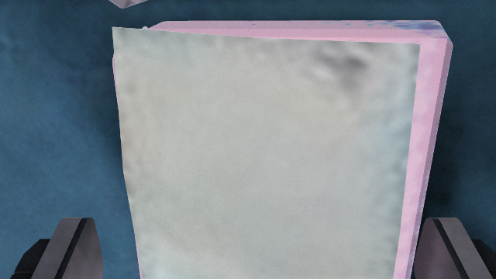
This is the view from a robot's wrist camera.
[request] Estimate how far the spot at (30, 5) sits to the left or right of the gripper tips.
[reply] Left 6.9 cm.
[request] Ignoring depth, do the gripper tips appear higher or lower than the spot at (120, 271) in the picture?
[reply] Higher.
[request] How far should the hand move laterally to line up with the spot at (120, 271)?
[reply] Left 5.2 cm.
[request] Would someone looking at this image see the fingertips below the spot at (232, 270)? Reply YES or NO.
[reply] NO.
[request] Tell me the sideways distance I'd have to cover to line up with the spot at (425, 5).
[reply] Right 4.1 cm.
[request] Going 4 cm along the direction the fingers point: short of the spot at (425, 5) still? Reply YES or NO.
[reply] NO.
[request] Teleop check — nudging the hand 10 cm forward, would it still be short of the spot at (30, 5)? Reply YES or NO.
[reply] NO.
